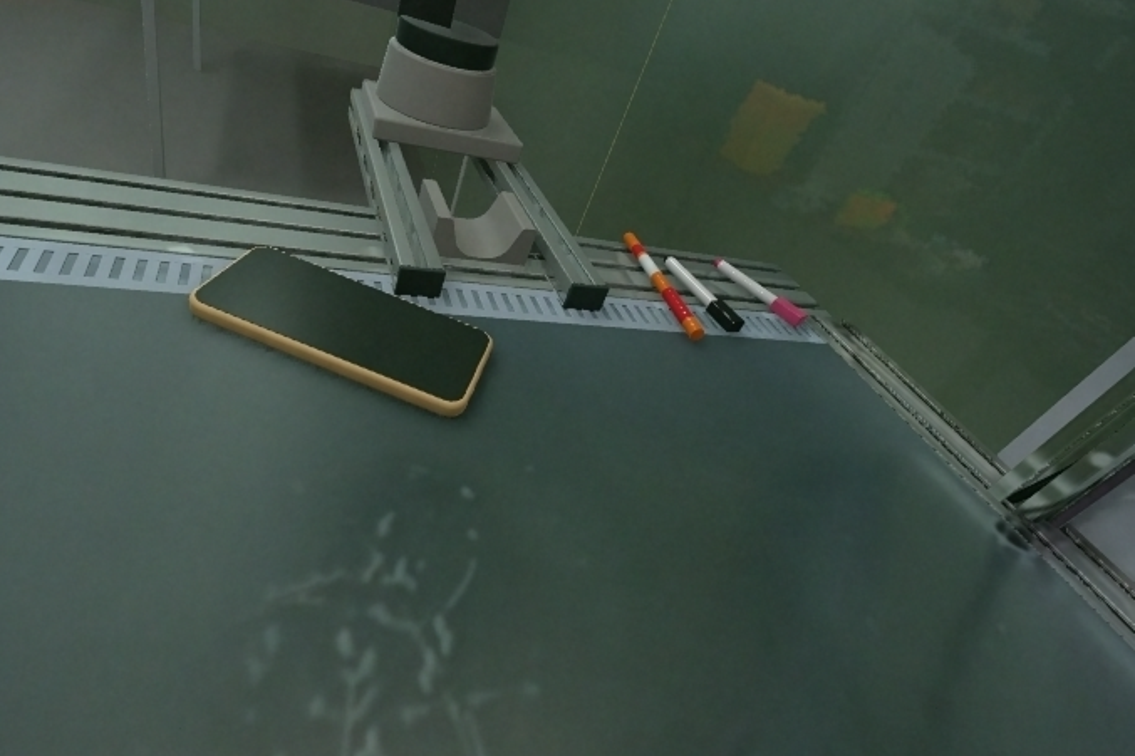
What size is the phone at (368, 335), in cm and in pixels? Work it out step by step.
Real size ~ 15.4 cm
Endpoints: (216, 274), (477, 379)
Size in the image = sqrt((477 - 216)**2 + (379 - 274)**2) = 281 px
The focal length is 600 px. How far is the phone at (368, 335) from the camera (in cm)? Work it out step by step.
Depth = focal length * real size / size in the image = 600 * 15.4 / 281 = 32.9 cm
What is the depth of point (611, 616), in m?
0.247
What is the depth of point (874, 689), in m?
0.255
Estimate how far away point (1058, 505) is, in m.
0.373
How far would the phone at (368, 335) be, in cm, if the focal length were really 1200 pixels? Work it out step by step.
Depth = focal length * real size / size in the image = 1200 * 15.4 / 281 = 65.8 cm
